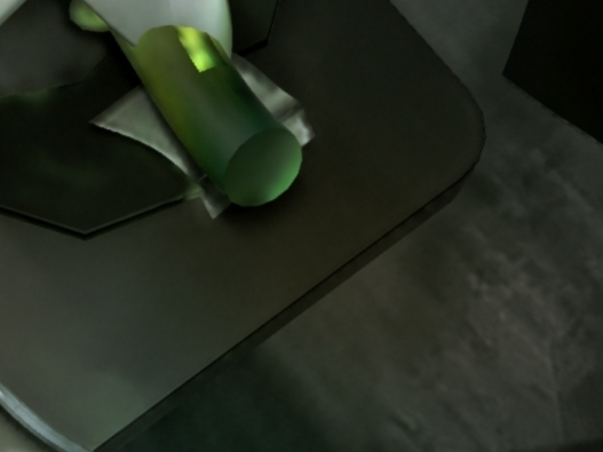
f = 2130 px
Determine the distance from the spot at (350, 246) to the spot at (169, 406).
1. 0.319 metres
2. 0.068 metres
3. 0.147 metres
2.
the camera and the spot at (164, 377) less than 0.4 metres apart?
1. No
2. Yes
1.
Find the depth of the spot at (534, 390).
1. 4.495 metres
2. 2.582 metres
3. 7.825 metres
4. 1.483 metres
4.
The spot at (350, 246) is how far from the camera?
1. 0.602 metres
2. 2.370 metres
3. 4.701 metres
4. 1.195 metres
1.
